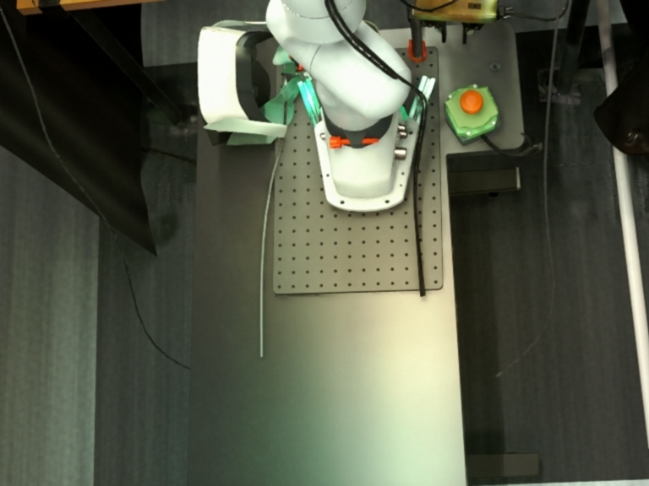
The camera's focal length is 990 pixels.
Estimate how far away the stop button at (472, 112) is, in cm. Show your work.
True span ~ 9.9 cm
Opposite edges: (447, 124), (495, 102)
Apparent span = sqrt((495 - 447)**2 + (124 - 102)**2) = 53 px
Depth = focal length * true span / apparent span = 990 * 9.9 / 53 = 184.9 cm
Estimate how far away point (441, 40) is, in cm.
184.1
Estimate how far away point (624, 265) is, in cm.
254.1
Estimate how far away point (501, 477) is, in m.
2.466
